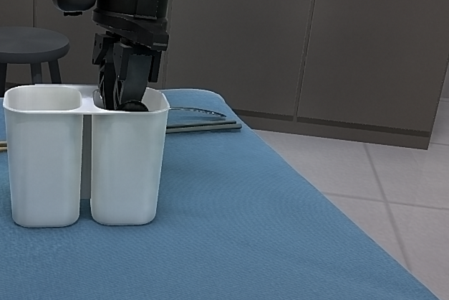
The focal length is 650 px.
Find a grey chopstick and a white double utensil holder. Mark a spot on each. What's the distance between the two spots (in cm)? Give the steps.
Grey chopstick: at (211, 128), depth ≈ 90.4 cm
White double utensil holder: at (53, 130), depth ≈ 60.9 cm
Gap in the image plane ≈ 16.5 cm
Depth gap = 90.4 - 60.9 = 29.5 cm
Straight-line distance = sqrt(gap in the image plane^2 + depth gap^2) = sqrt(16.5^2 + 29.5^2) = 33.8 cm
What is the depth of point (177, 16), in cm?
218.6
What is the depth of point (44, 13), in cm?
223.6
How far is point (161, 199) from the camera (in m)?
0.718
